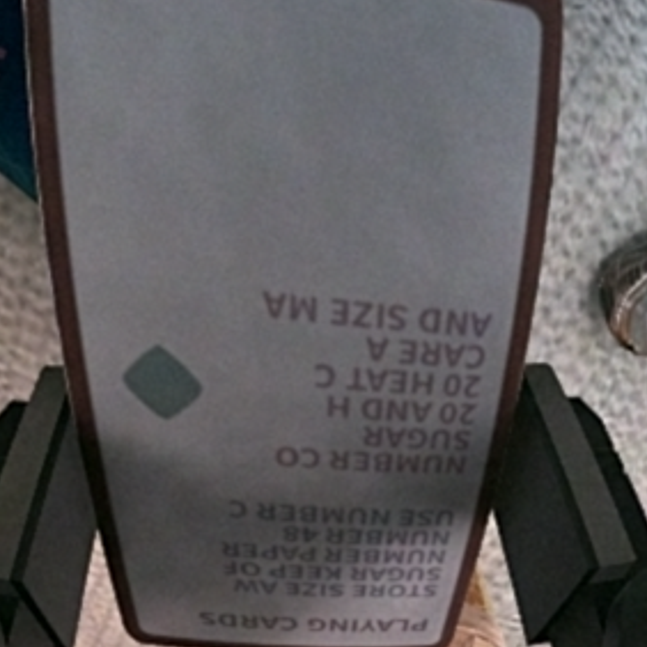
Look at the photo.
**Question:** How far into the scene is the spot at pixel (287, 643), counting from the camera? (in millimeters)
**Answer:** Close to 101 mm.

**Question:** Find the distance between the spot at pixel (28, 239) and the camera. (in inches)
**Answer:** Somewhere near 7.3 in.

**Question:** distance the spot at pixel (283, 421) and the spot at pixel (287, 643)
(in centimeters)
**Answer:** They're about 5.0 cm apart.

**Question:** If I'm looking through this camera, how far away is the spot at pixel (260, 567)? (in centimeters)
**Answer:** The camera is 9.1 cm from the spot at pixel (260, 567).

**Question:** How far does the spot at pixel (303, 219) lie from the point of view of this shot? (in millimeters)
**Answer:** Roughly 67 mm from the viewpoint.

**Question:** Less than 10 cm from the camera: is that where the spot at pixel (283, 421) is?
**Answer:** yes

